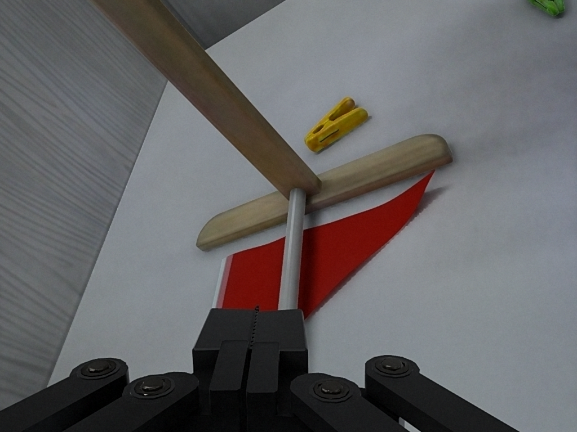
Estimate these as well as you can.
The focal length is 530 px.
Looking at the yellow clip located at (316,138) and the surface at (510,171), what sits nearer the lens is the surface at (510,171).
Of the pair the surface at (162,377) and the wooden stand located at (239,129), the one farther out is the wooden stand located at (239,129).
The camera sees the red triangle flag located at (321,268) at a depth of 365mm.
Of the surface at (72,44) and the surface at (484,166), the one in front from the camera's view is the surface at (484,166).
